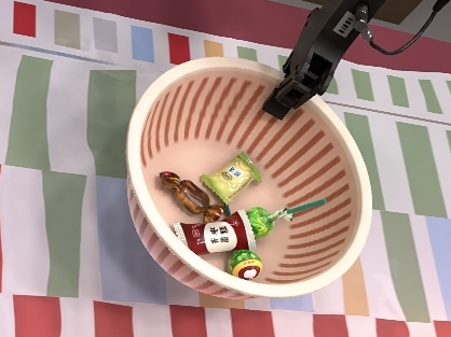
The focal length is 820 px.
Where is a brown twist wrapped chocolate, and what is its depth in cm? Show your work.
Location: (212, 214)
Edge pixels: (159, 175), (219, 217)
Size in the image = sqrt((219 - 159)^2 + (217 - 175)^2) = 73 px
Actual size: about 5.7 cm
Distance = focal length * actual size / size in the image = 820 * 5.7 / 73 = 64.0 cm
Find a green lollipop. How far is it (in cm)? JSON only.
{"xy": [267, 221], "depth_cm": 63.8}
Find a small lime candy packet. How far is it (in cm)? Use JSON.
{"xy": [223, 185], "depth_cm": 65.4}
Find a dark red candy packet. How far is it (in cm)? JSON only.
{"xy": [202, 237], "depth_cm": 61.3}
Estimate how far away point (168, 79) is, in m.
0.586
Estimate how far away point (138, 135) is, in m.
0.555
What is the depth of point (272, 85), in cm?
63.4
